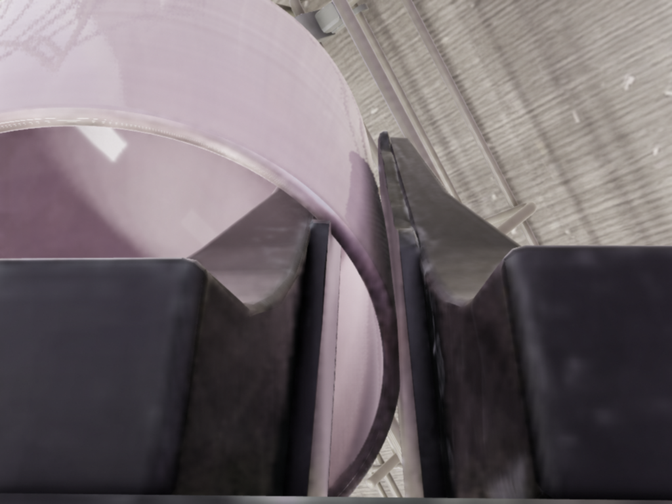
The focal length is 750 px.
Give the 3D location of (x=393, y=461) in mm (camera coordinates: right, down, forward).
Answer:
(23, 83, 297)

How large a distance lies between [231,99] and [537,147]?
0.815 feet

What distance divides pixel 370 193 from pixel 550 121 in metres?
0.218

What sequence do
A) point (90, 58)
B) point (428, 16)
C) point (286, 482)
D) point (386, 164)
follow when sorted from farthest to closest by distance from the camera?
point (428, 16)
point (386, 164)
point (90, 58)
point (286, 482)

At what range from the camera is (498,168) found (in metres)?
0.301

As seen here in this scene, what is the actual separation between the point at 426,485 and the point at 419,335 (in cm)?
1.7

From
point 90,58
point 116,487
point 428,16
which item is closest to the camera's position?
point 116,487

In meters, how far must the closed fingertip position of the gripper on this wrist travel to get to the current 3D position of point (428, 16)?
0.215

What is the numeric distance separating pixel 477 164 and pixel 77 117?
28.0 cm

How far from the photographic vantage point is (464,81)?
339 millimetres

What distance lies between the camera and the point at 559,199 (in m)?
0.332

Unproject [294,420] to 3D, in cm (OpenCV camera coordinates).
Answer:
(-0.5, 1.9, 8.4)

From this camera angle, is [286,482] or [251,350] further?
[286,482]

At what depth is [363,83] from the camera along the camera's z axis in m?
0.376

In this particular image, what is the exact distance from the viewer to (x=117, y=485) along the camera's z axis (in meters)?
0.034

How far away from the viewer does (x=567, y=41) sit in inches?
11.92

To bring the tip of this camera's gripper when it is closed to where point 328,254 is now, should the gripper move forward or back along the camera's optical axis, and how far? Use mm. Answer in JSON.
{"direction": "back", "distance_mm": 44}

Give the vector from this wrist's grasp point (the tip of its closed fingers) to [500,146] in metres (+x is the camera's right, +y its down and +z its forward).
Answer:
(0.070, -0.025, 0.196)

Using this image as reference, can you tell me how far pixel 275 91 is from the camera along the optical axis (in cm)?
11.6

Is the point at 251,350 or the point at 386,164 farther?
the point at 386,164

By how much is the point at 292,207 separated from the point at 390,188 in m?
0.019

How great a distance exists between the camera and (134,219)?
0.602 ft

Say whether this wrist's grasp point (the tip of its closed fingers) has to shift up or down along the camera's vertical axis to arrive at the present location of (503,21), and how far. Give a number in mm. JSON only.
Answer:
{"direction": "up", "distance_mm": 74}

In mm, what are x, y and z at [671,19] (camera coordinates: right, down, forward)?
(123, -85, 276)

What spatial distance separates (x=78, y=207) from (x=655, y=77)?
0.220 m

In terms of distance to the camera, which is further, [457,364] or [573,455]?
[457,364]

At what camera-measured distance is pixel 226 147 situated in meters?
0.095
